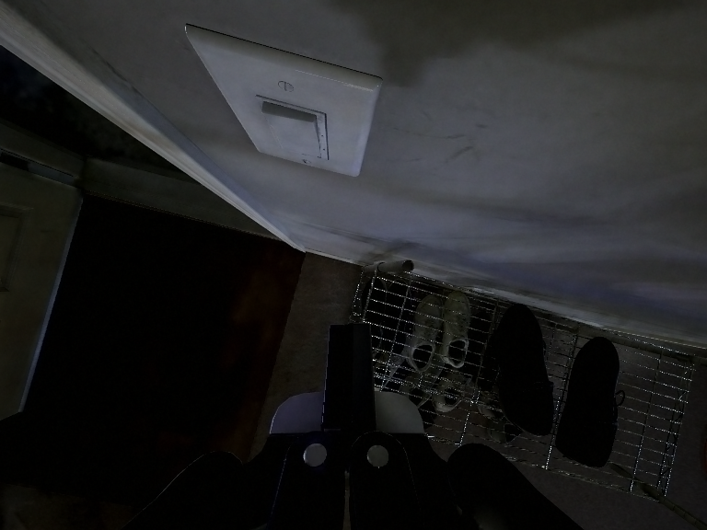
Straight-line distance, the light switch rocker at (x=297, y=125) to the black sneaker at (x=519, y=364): 82.9 cm.
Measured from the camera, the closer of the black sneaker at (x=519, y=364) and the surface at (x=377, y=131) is the surface at (x=377, y=131).
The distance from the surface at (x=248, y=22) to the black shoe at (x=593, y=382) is 101.6 cm.
